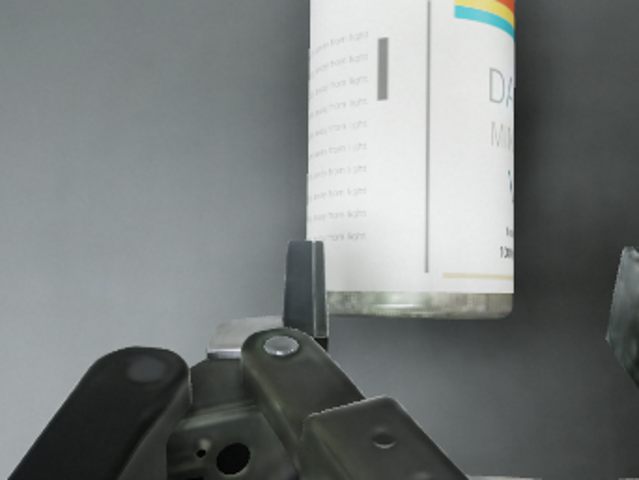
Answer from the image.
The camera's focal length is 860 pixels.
Find the depth of the spot at (425, 62). Report lengths in centimetres. -> 18.8
Find the depth of the white pill bottle near (387, 122). Report lengths in centimetres. -> 18.9
Find the depth of the spot at (524, 249). Report lengths in centimetres. -> 23.6
Find the depth of the spot at (144, 86). Report lengths in centimetres. -> 23.9
